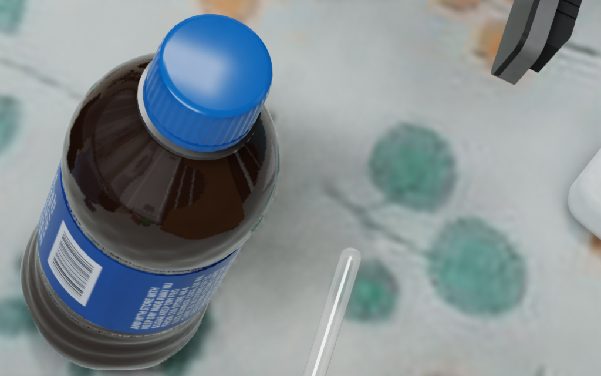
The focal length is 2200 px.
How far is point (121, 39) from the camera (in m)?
0.722
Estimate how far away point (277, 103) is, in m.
0.727
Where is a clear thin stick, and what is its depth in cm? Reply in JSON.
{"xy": [326, 343], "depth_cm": 68.9}
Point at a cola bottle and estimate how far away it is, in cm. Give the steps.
Pixel: (136, 201)
Edges: (53, 179), (232, 263)
Size in pixels = √((232 - 53)² + (263 - 179)²) = 198 px
True size ≈ 5.4 cm
Depth = focal length × true size / size in pixels = 2200 × 5.4 / 198 = 60.0 cm
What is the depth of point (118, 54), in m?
0.720
